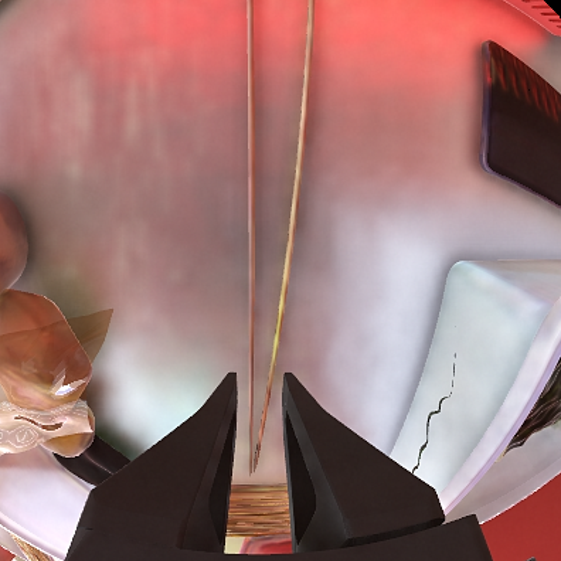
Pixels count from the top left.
Whether the black rectangular slab at pixel (530,143) is to the gripper's right. Write 1 for yes and 0 for no.
1
Whether pixel (343,55) is to the gripper's right. Write 1 for yes and 0 for no.
1
Whether pixel (65,469) is to the gripper's right. Write 1 for yes and 0 for no.
0
how far up or down should you move the gripper, in its own frame, to line up on the wooden skewer at pixel (251,85) (meters)? Leave out the unit. Use signs: + is up.
0.114
What about pixel (250,369), within 0.027 m of the jaw tips? Write 1 for yes and 0 for no.
0
From the jaws, how far left or right is the wooden skewer at pixel (251,85) (meters)? Leave out the unit. Count right as positive.
-0.005
How much higher or lower than the tool line is pixel (65,469), as seen by the wrist camera (meters)? Leave out the unit. Use signs: + is up.
-0.160
How far away along the pointing direction is the black rectangular slab at pixel (530,143) from the gripper fingertips (meters)? Leave out the unit.
0.044
